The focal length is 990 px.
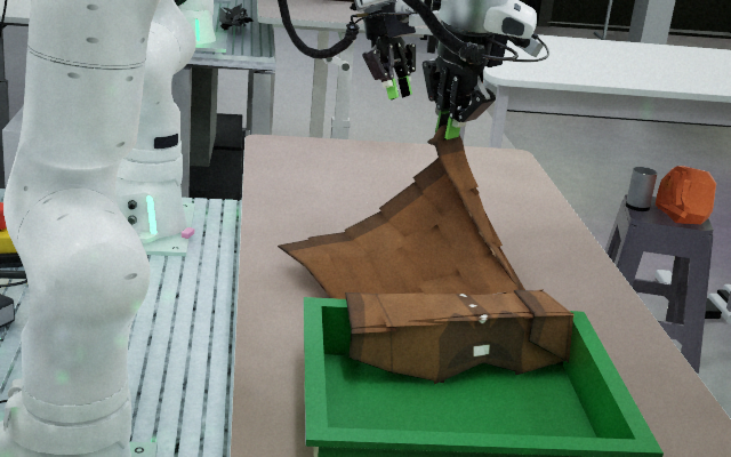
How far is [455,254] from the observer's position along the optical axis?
144.5 centimetres

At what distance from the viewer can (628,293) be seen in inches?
59.77

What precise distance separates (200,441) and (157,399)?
114 millimetres

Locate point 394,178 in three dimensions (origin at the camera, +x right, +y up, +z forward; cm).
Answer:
(5.6, 9.5, 188.9)

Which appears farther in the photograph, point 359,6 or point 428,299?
point 359,6

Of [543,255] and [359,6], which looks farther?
[359,6]

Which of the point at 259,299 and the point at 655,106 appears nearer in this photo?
the point at 259,299

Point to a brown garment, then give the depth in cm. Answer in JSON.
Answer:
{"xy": [444, 325], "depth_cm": 121.2}

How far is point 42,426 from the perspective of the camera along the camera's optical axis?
1046 millimetres

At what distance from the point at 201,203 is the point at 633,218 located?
4.907 ft

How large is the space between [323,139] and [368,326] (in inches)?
36.50

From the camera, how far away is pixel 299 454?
1.070 meters

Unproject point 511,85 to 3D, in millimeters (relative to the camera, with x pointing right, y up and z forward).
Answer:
(389, 383, 2647)

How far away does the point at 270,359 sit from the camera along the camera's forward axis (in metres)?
1.244

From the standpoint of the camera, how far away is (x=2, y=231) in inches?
67.25

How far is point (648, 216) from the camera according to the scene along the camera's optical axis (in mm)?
3029

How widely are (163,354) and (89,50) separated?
688mm

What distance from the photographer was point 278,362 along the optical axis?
1.238m
